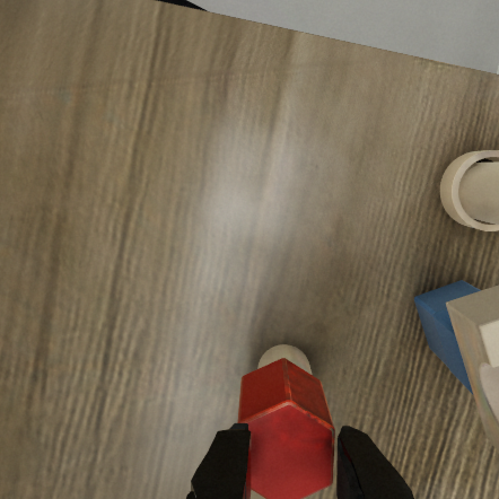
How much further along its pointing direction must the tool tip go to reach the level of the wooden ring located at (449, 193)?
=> roughly 6cm
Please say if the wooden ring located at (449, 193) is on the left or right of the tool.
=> right
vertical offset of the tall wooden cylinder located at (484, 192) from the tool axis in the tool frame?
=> 10cm up
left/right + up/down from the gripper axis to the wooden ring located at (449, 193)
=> 8cm right; 10cm up
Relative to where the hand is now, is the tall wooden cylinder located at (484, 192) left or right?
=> right
